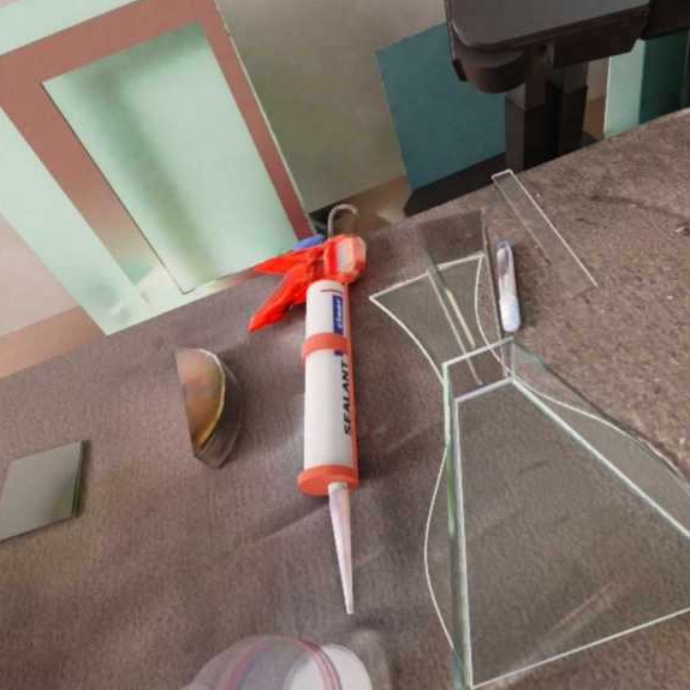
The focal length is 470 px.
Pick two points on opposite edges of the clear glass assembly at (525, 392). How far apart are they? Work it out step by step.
True span ≈ 38.1 cm
Edge pixels: (460, 212), (614, 636)
Span in pixels = √((614 − 460)² + (636 − 212)²) = 451 px
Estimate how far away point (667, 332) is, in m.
0.446
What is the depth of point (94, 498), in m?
0.484
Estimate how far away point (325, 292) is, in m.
0.518
